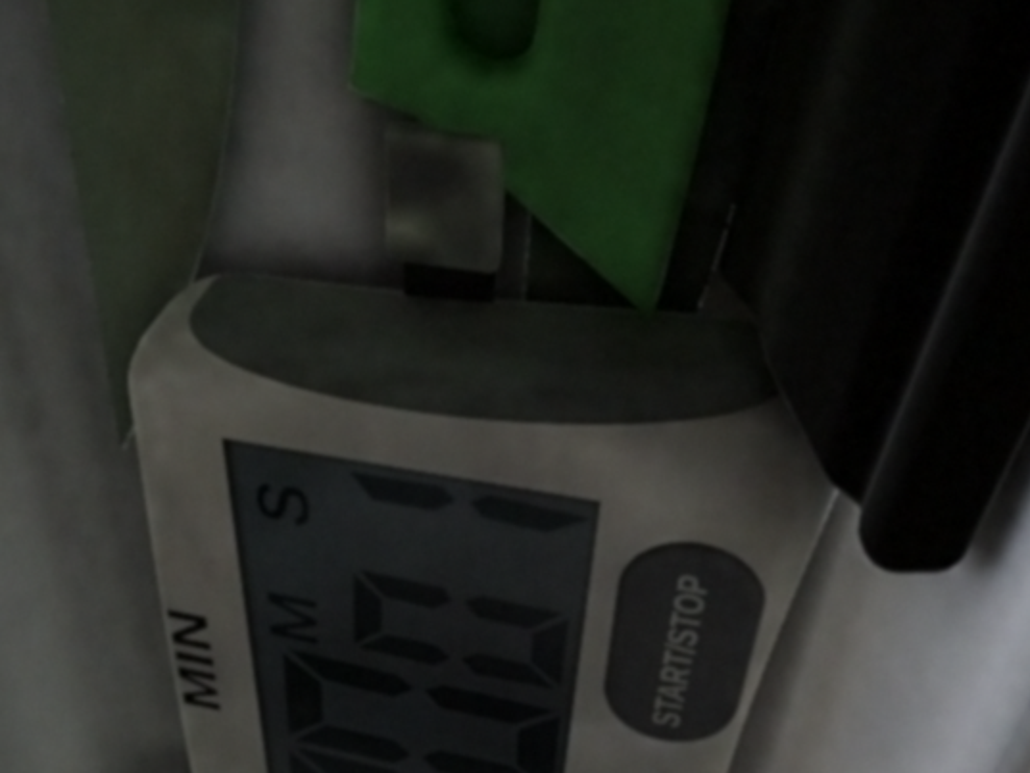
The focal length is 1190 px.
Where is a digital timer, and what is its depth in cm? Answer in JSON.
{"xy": [456, 722], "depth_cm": 12.3}
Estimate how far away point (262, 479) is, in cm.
10.7
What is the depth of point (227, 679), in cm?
12.8
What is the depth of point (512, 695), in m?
0.12
